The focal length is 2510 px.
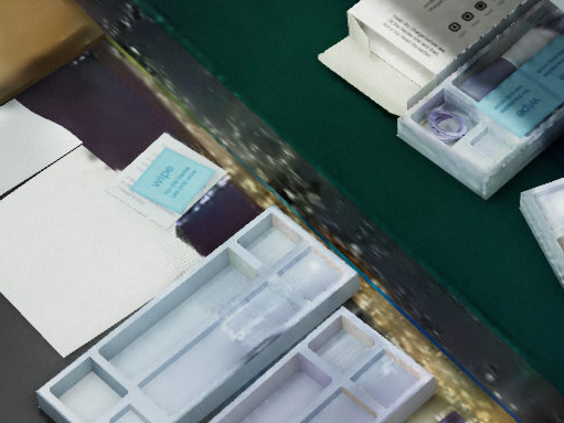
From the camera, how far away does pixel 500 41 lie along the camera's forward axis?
2112 millimetres

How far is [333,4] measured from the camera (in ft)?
7.16

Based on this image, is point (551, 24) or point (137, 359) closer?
point (137, 359)

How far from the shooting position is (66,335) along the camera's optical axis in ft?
6.55

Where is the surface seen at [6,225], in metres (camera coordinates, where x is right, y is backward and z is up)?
(-0.226, -2.065, -0.012)

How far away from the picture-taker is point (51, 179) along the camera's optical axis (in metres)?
2.09

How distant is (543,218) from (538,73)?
150mm

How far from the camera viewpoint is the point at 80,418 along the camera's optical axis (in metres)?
1.94

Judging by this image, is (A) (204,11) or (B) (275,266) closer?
(B) (275,266)

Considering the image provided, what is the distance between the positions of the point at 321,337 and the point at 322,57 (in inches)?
11.32

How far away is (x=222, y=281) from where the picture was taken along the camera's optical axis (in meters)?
2.01

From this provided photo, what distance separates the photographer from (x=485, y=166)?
203.2 centimetres

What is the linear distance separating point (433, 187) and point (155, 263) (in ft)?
0.77

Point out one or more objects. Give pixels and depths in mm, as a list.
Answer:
- packet [554,66]: 2087 mm
- empty tray [334,406]: 1913 mm

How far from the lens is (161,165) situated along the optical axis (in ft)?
6.85

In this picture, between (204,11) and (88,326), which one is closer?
(88,326)

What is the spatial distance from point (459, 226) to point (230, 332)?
211mm

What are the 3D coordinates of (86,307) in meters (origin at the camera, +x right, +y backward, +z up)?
(-0.156, -2.009, -0.077)
